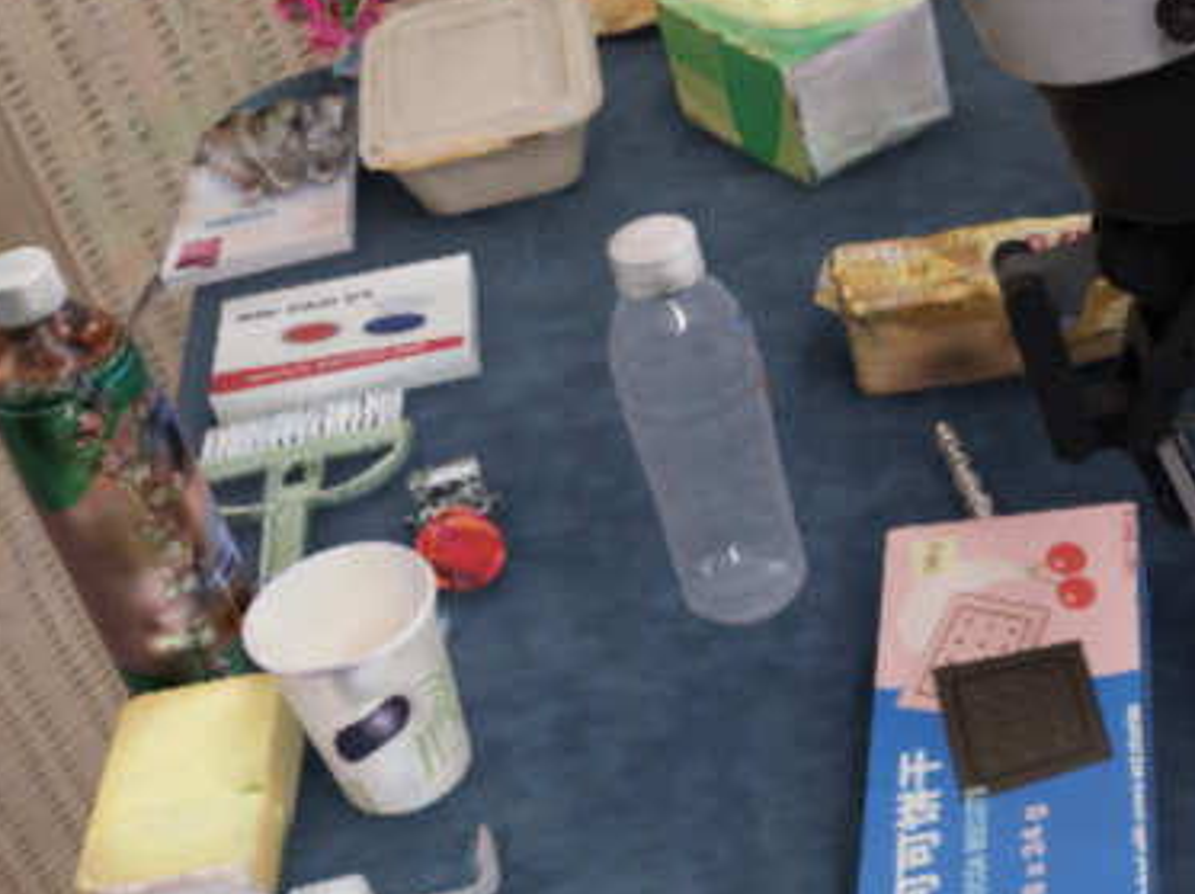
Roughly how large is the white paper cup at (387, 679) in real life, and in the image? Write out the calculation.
True size ≈ 10.5 cm
Edges: (304, 558), (458, 781)
Size in pixels = √((458 - 304)² + (781 - 558)²) = 271 px
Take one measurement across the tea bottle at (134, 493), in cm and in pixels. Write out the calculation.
True size ≈ 6.5 cm
Edges: (48, 537), (198, 462)
Size in pixels = √((198 - 48)² + (537 - 462)²) = 168 px
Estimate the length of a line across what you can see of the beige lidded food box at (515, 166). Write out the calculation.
True size ≈ 9.5 cm
Edges: (419, 199), (586, 143)
Size in pixels = √((586 - 419)² + (199 - 143)²) = 176 px
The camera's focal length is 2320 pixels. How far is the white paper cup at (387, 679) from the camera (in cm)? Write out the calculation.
Distance from the camera = focal length × true size / size in pixels = 2320 × 10.5 / 271 = 89.9 cm
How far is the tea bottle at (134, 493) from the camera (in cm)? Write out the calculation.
Distance from the camera = focal length × true size / size in pixels = 2320 × 6.5 / 168 = 89.8 cm
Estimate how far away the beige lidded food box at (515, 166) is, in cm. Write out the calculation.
Distance from the camera = focal length × true size / size in pixels = 2320 × 9.5 / 176 = 125.2 cm
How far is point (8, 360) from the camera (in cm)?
87.8
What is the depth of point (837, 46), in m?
1.171
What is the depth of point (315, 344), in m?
1.148
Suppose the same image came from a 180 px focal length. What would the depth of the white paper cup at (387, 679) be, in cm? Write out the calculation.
Distance from the camera = focal length × true size / size in pixels = 180 × 10.5 / 271 = 7.0 cm
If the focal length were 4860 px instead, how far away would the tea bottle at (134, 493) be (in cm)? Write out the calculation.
Distance from the camera = focal length × true size / size in pixels = 4860 × 6.5 / 168 = 188.0 cm
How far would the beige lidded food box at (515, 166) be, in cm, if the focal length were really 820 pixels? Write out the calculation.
Distance from the camera = focal length × true size / size in pixels = 820 × 9.5 / 176 = 44.3 cm
